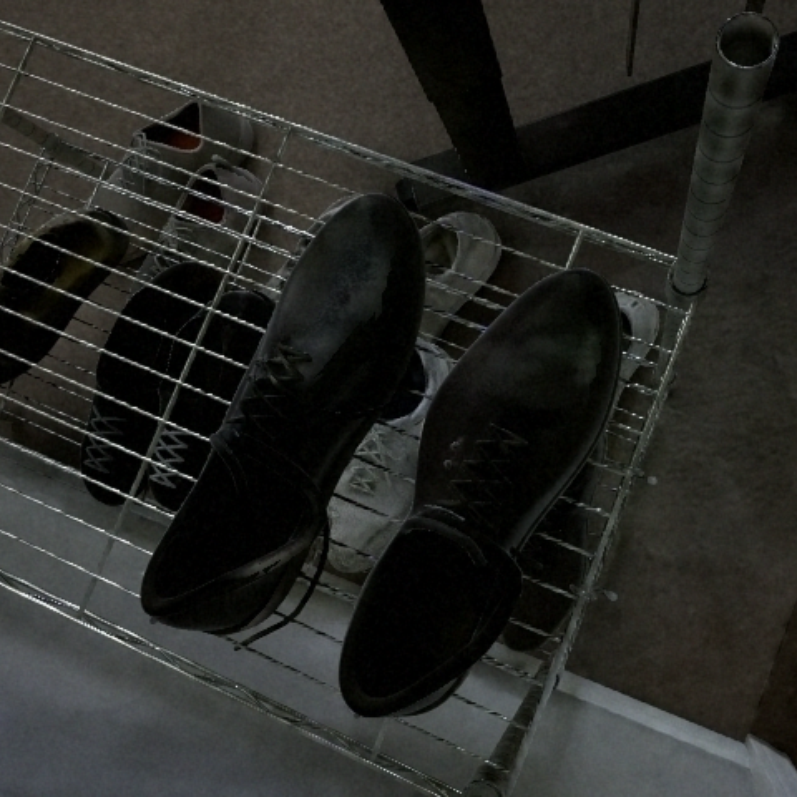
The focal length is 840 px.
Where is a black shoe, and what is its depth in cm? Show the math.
Location: (540, 407)
Edges: (383, 717), (583, 267)
Apparent size = sqrt((583 - 383)^2 + (717 - 267)^2) = 492 px
Real size ≈ 29.4 cm
Distance from the camera = focal length * real size / apparent size = 840 * 29.4 / 492 = 50.2 cm
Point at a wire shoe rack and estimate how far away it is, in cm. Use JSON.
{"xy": [718, 160], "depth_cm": 36.5}
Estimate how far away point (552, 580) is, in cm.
94.0
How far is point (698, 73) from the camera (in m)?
1.148
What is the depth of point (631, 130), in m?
1.150
